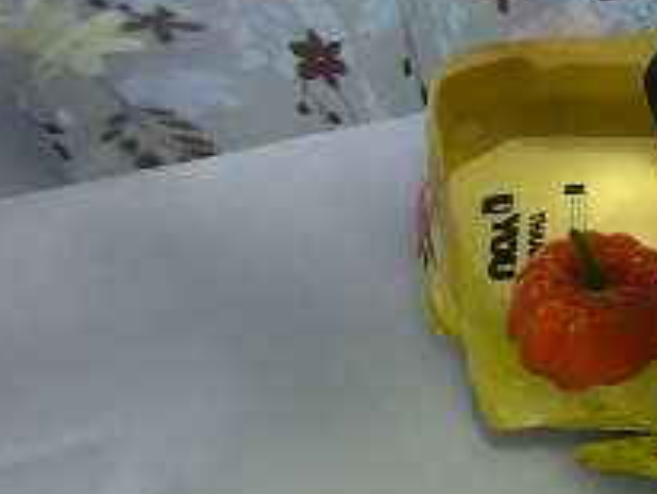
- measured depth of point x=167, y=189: 58.8 centimetres
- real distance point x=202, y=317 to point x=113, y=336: 4.9 centimetres
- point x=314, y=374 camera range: 42.2 centimetres
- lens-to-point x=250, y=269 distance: 50.0 centimetres
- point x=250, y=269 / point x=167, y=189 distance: 12.1 centimetres
